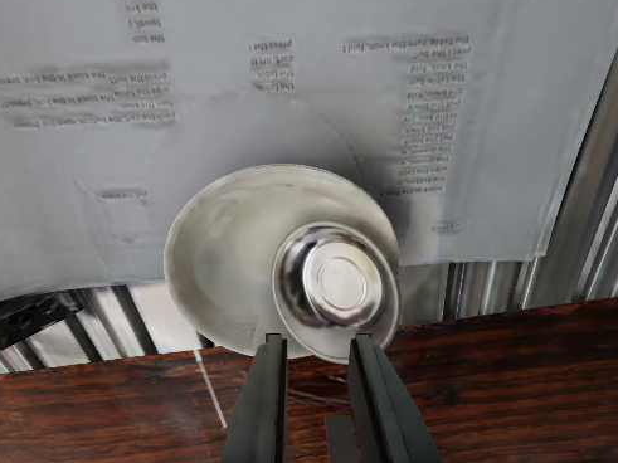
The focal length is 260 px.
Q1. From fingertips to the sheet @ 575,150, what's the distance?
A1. 15.3 centimeters.

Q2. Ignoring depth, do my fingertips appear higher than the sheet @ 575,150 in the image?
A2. Nope.

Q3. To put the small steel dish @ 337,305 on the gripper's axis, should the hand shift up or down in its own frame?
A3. Down.

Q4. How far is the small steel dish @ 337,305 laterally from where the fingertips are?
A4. 1.4 centimeters right.

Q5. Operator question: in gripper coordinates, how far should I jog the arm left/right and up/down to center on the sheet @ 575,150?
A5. 12.6 centimeters right, 5.8 centimeters up.

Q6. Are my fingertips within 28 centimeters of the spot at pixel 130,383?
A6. Yep.

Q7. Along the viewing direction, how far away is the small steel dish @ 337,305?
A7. 13.2 centimeters.

